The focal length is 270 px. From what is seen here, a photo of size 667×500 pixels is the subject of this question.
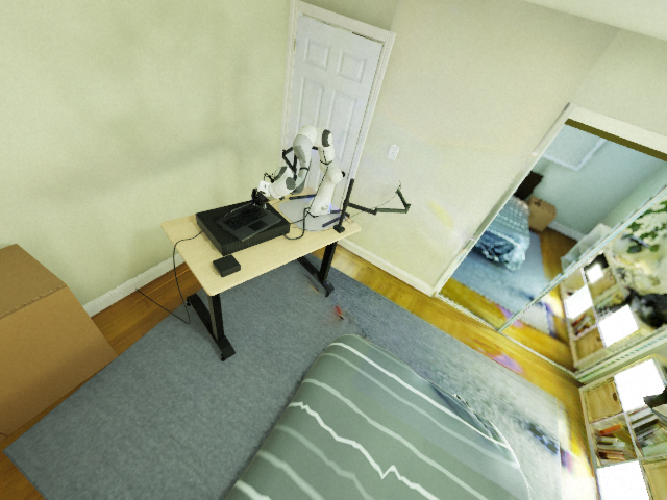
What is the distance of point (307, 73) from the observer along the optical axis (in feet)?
8.03

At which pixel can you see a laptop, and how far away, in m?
(252, 222), 1.761 m

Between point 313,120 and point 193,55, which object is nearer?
point 193,55

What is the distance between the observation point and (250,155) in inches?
107.21

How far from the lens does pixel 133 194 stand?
1.94 m

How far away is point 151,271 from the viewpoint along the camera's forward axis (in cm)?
239.6

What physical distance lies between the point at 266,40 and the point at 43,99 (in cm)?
156.1

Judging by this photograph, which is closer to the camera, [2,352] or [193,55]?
[2,352]

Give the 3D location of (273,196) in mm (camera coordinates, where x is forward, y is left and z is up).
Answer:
(1486, 329, 298)

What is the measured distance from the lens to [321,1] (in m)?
2.10

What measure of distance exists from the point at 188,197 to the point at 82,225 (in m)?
0.73

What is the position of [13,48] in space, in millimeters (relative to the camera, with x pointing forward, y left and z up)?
(1206, 1359, 859)

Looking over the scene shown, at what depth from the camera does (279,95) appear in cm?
264.5

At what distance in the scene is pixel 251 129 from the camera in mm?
2561

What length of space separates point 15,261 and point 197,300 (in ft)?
3.38

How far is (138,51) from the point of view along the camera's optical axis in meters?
1.56

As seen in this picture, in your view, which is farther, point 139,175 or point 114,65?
point 139,175

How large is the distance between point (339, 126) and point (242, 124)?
88.3 centimetres
